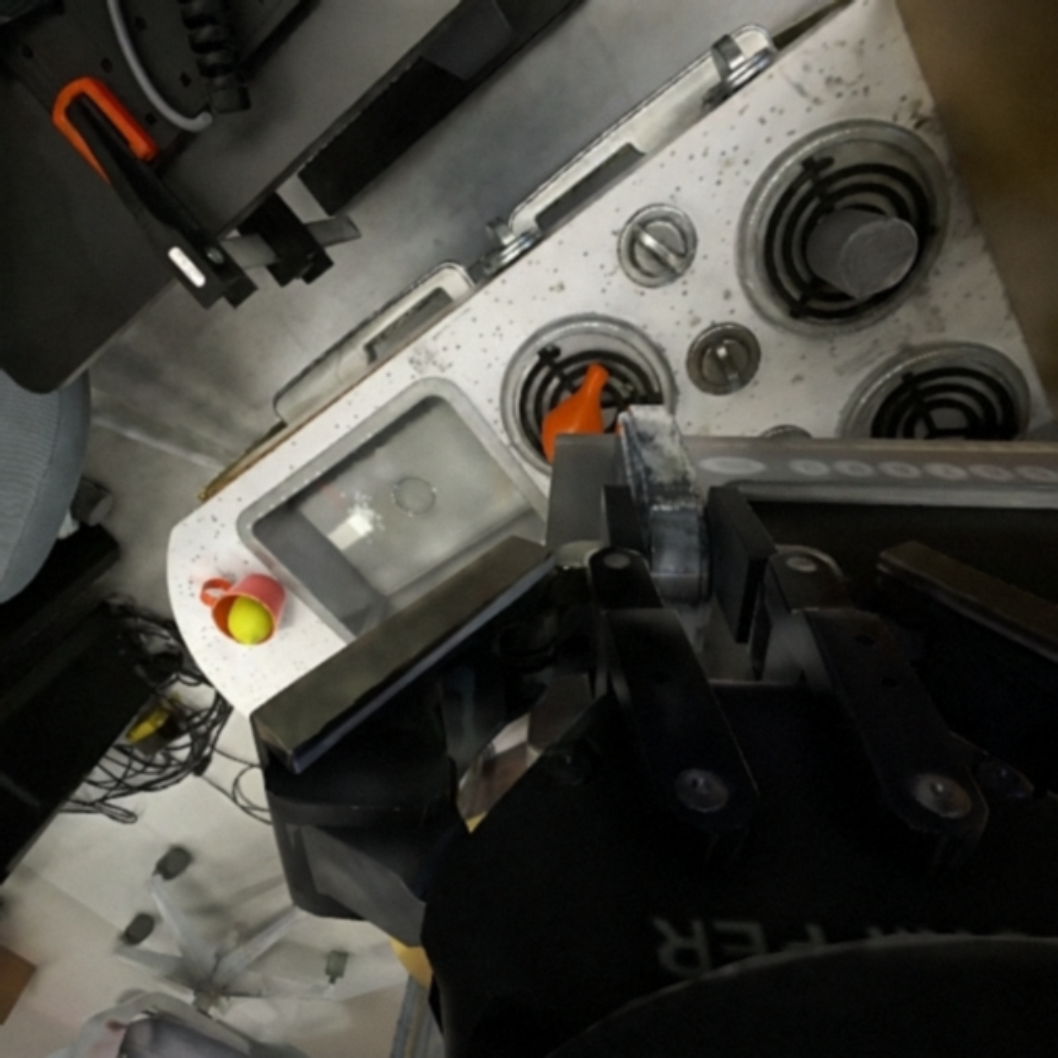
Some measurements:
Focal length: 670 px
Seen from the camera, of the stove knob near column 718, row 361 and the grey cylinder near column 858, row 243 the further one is the stove knob.
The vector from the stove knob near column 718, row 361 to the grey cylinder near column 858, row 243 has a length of 12.2 cm.
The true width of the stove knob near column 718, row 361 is 3.6 cm.
